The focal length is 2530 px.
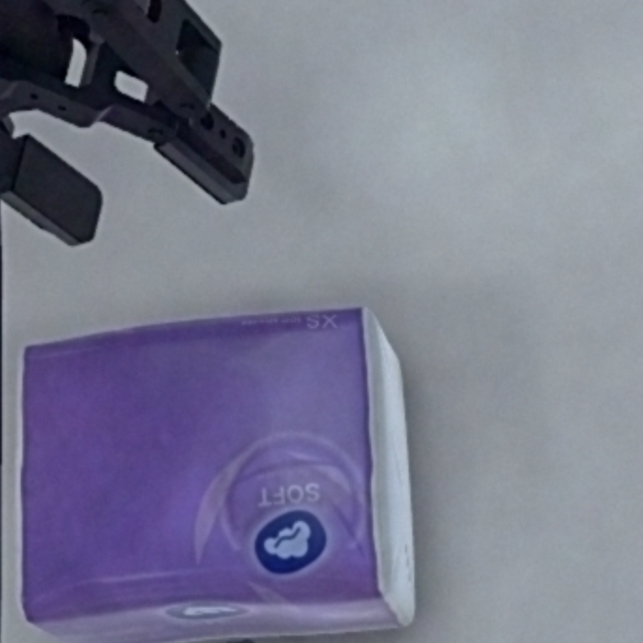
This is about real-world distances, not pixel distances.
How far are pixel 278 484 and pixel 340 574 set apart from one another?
36mm

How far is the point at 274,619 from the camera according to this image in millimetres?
852

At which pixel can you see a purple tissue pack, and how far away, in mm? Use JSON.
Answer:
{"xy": [203, 433], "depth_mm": 831}

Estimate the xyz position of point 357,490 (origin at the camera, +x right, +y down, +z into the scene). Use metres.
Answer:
(0.012, 0.054, 0.816)

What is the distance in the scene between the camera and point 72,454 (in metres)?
0.84

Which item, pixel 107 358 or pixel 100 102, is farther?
pixel 107 358

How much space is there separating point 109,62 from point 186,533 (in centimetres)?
16.0

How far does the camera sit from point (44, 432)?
0.85 metres

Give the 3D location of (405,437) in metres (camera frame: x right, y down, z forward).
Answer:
(0.029, 0.040, 0.876)

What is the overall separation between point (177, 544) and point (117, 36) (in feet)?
0.60

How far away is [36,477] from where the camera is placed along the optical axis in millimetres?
845

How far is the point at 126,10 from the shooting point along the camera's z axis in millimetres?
719

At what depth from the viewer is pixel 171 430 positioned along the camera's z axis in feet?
2.74

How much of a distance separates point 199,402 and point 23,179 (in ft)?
0.30

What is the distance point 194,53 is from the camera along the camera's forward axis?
2.481 ft

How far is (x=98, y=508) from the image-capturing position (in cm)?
83.6
